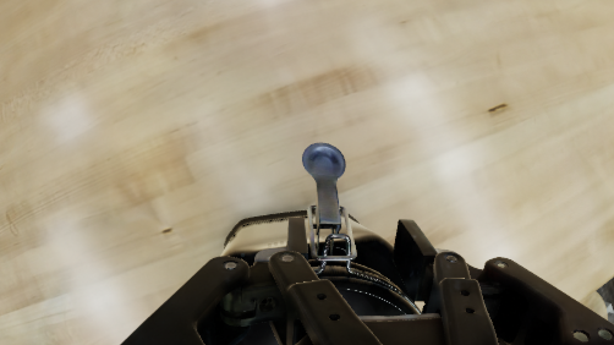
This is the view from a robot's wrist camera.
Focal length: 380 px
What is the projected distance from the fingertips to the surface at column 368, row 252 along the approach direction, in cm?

1.8 cm

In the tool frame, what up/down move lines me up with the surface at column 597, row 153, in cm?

up by 1.0 cm

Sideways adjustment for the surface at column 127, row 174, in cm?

left by 17.1 cm

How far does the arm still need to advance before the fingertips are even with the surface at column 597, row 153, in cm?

17.3 cm

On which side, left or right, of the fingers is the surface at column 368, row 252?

right

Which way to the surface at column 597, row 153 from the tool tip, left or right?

right

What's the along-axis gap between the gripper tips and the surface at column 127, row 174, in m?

0.152 m

